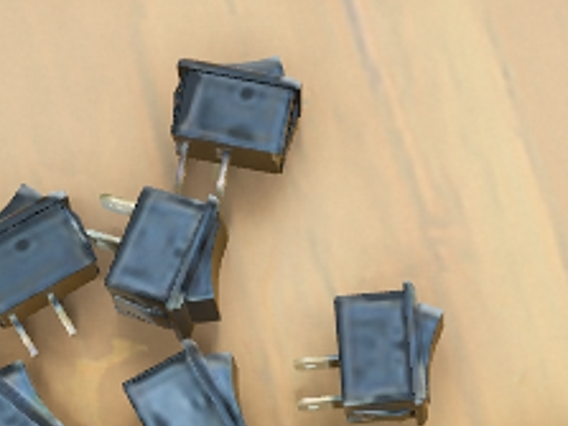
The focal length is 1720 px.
The camera is separated from the point at column 360, row 348 by 276 millimeters.
Between the point at column 413, row 366 and the point at column 179, row 241, the distance is 43 millimeters.
The Euclidean distance from the point at column 383, row 411 to the point at column 159, row 207 measures 49 millimeters.
The point at column 413, row 366 sits 273 millimeters from the camera.
The z-distance from the camera to the point at column 156, row 304 is 279 millimeters.
The estimated depth of the point at column 179, row 241 from the camera is 281 millimeters.
The vector from the point at column 156, row 304 to the point at column 360, row 348 has a length of 34 millimeters.
From the look of it, the point at column 159, row 207 is 284 millimeters from the camera.
